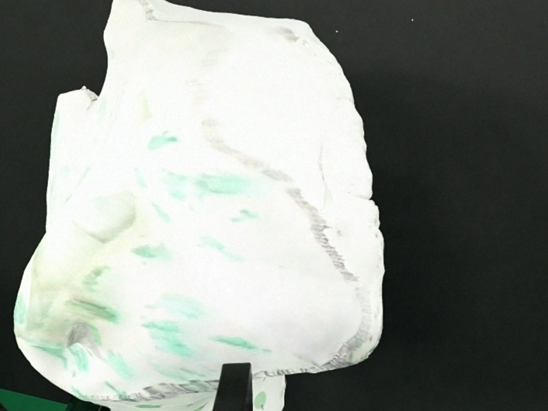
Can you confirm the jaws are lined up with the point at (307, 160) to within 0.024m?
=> no
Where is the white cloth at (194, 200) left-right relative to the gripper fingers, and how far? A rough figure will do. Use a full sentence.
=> The left/right gap between the gripper fingers and the white cloth measures 0.07m to the left.
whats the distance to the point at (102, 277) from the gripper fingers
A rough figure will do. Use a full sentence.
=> From the fingertips, the distance to the point at (102, 277) comes to 0.12m.
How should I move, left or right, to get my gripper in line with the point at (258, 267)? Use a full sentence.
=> The lateral correction needed for the point at (258, 267) is to the left.
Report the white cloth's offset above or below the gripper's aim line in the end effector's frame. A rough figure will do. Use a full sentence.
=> In the wrist camera image, the vertical offset of the white cloth from the gripper's pointing line is 0.04m up.
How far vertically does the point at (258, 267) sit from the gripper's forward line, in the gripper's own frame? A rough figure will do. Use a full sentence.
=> In the gripper frame, the vertical correction needed to align with the point at (258, 267) is 0.01m up.
